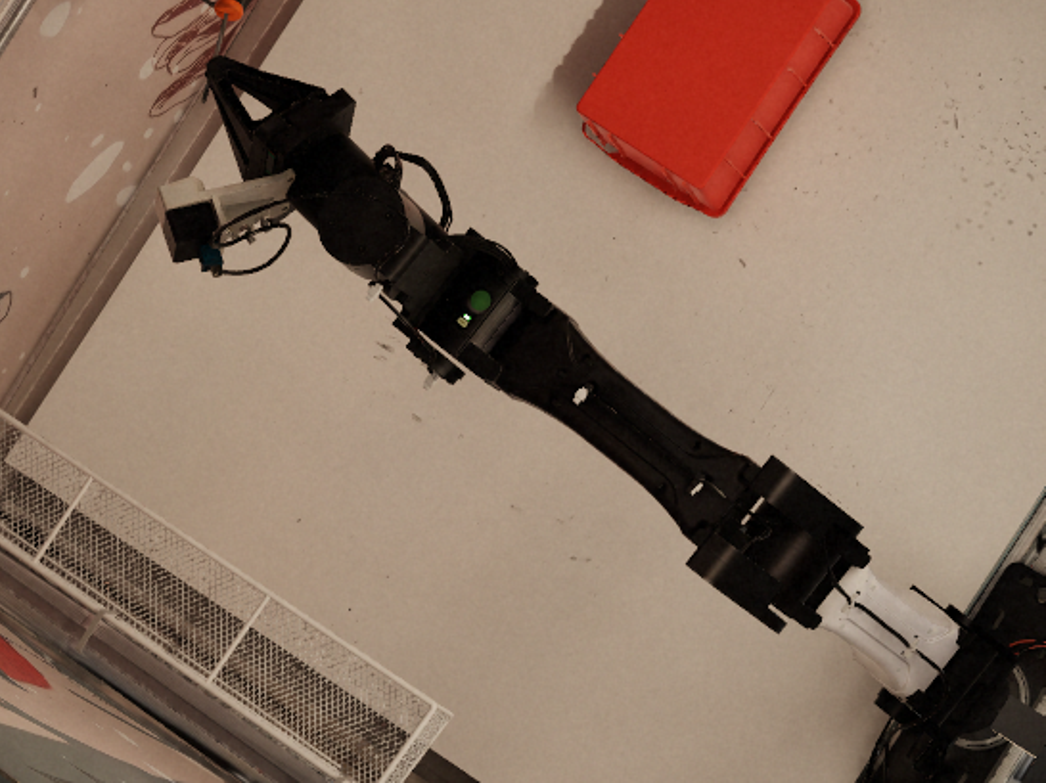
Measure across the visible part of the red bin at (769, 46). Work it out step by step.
Physical span ≈ 13.8 cm
Opposite edges: (638, 13), (790, 115)
Apparent span = √((790 − 638)² + (115 − 13)²) = 183 px
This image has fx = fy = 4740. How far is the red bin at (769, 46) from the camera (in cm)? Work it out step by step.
Depth = focal length × physical span ÷ apparent span = 4740 × 13.8 ÷ 183 = 357.4 cm
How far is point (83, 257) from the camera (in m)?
3.71
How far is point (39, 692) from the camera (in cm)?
304.0
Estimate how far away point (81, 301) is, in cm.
371.2
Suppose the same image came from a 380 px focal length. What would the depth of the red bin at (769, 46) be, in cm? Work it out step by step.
Depth = focal length × physical span ÷ apparent span = 380 × 13.8 ÷ 183 = 28.7 cm
